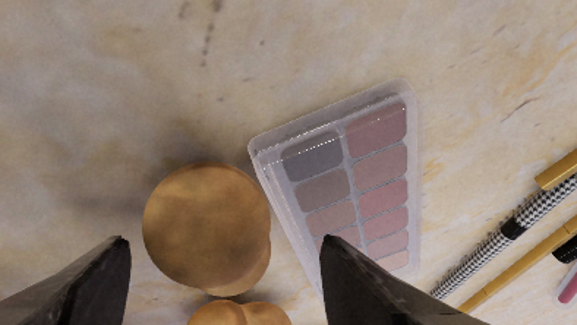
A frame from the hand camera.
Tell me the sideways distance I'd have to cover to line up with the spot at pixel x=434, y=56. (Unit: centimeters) 6.2 cm to the right
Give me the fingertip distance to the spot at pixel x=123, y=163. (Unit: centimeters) 3.8 cm
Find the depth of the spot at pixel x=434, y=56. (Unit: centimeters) 13.8 cm
